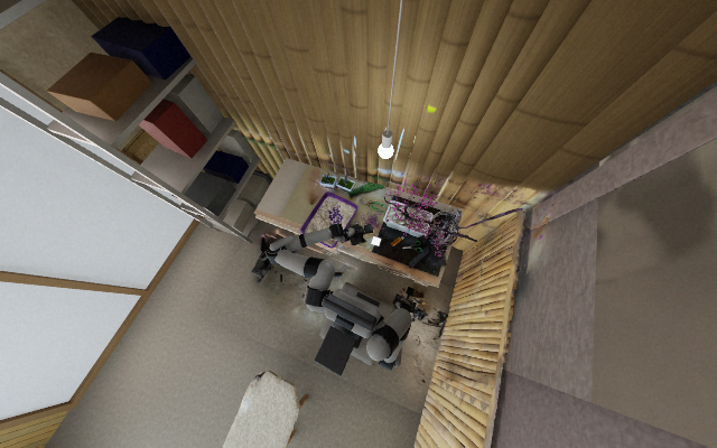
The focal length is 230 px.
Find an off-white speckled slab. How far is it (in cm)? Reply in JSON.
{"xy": [255, 429], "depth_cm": 136.5}
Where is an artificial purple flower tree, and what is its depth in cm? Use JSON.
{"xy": [430, 224], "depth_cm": 110.1}
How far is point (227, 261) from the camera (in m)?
2.22
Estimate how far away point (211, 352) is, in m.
1.92
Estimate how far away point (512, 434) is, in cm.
88.1
